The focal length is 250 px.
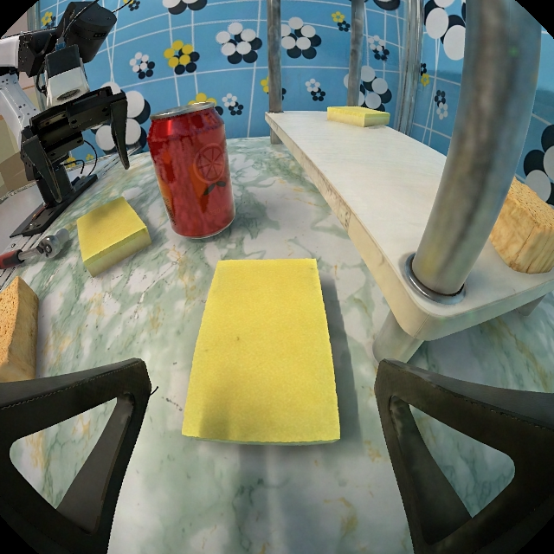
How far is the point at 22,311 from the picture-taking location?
12.8 cm

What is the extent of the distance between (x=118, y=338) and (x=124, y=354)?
1.6 cm

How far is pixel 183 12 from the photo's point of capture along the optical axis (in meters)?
0.323

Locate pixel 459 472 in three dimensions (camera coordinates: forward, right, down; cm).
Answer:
(8.0, 9.7, 10.4)

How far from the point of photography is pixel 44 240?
0.198 meters

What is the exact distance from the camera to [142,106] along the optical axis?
19.09 inches

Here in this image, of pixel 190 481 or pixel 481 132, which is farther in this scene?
pixel 190 481

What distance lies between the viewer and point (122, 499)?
7.5 centimetres

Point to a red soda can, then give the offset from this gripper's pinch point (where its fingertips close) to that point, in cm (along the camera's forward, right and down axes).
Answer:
(176,137), offset (7.2, -6.6, -13.3)

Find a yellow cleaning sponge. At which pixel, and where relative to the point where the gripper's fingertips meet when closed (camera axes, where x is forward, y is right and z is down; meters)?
(272, 389), offset (0.028, 0.003, 0.016)

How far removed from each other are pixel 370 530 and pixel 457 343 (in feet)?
0.423

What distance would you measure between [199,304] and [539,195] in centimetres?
47.7

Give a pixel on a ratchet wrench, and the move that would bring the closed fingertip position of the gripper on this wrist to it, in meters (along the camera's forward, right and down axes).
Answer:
(48,245), offset (0.124, -0.253, -0.070)

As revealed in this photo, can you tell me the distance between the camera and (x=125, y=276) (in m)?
0.191

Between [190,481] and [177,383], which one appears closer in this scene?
[190,481]

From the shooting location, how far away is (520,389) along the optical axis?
10.4 centimetres

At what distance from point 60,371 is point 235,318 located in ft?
0.459

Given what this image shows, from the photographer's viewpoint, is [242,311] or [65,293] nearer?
[242,311]

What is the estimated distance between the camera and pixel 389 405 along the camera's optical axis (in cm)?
6.5

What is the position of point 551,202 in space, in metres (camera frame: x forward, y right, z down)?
(0.195, 0.400, -0.109)
